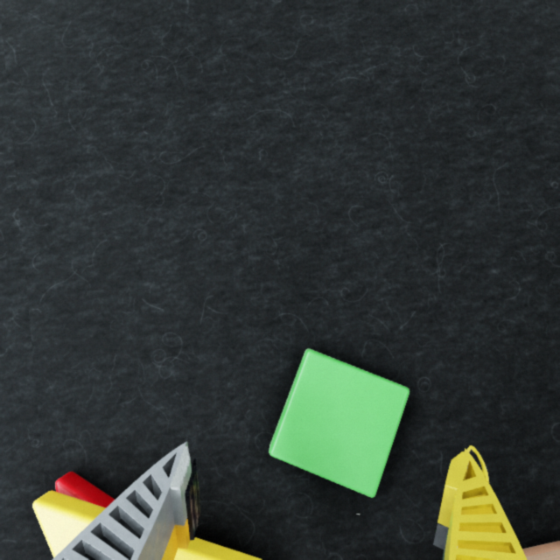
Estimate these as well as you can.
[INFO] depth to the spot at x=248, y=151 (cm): 14
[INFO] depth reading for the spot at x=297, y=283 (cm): 13
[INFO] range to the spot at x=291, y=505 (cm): 12
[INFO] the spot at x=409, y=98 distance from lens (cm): 14
